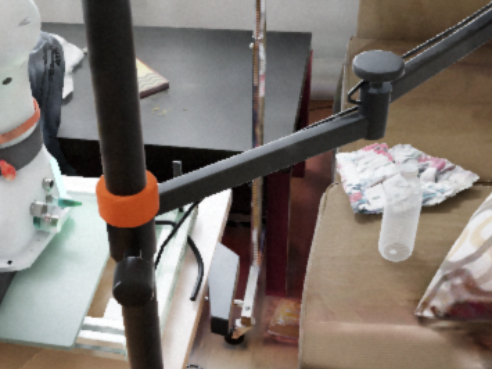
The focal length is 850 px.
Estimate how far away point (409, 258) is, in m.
1.56
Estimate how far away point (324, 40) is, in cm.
272.4
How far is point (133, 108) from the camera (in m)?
0.60
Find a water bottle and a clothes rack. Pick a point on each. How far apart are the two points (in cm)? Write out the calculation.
Water bottle: at (398, 207), depth ≈ 147.1 cm
Clothes rack: at (251, 292), depth ≈ 203.6 cm
Offset in the image plane ≈ 24.2 cm
Depth offset = 203.6 - 147.1 = 56.5 cm
Total distance = sqrt(offset in the image plane^2 + depth offset^2) = sqrt(24.2^2 + 56.5^2) = 61.5 cm
